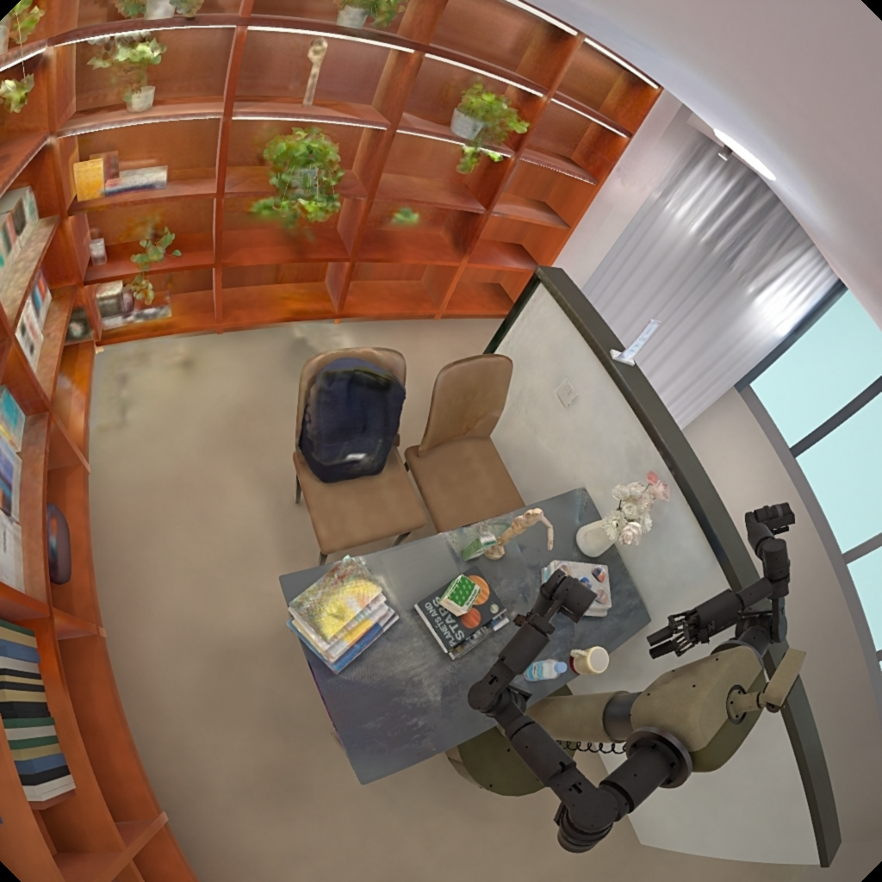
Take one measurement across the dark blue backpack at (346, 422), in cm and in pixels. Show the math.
True size ≈ 33.9 cm
Opposite edges: (304, 408), (394, 438)
Size in pixels = √((394 - 304)² + (438 - 408)²) = 95 px
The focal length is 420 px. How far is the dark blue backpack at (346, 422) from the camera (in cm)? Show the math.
Depth = focal length × true size / size in pixels = 420 × 33.9 / 95 = 149.9 cm
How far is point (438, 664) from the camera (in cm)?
105.6
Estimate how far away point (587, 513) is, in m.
1.530
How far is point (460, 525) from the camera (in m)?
1.664
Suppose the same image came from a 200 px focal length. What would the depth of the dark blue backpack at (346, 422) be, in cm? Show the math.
Depth = focal length × true size / size in pixels = 200 × 33.9 / 95 = 71.4 cm
